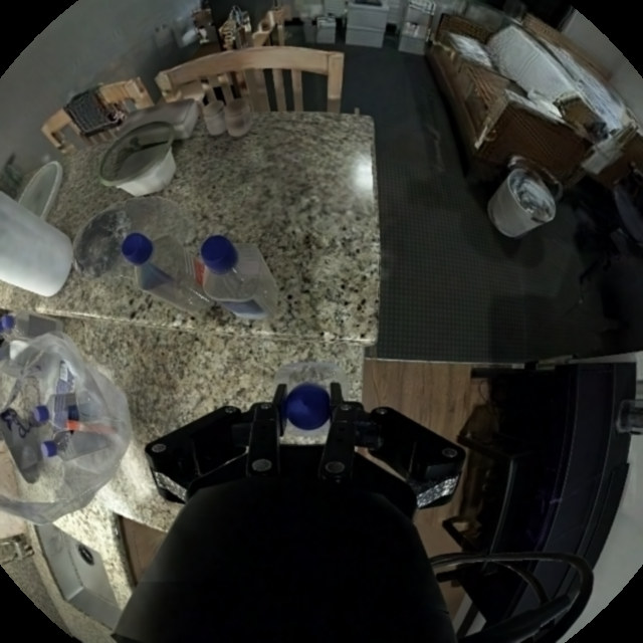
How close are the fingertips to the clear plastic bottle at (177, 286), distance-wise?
The clear plastic bottle at (177, 286) is 0.211m away.
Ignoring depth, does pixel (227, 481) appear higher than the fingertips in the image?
No.
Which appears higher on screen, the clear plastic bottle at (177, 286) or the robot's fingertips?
In the picture, the clear plastic bottle at (177, 286) appears higher than the robot's fingertips.
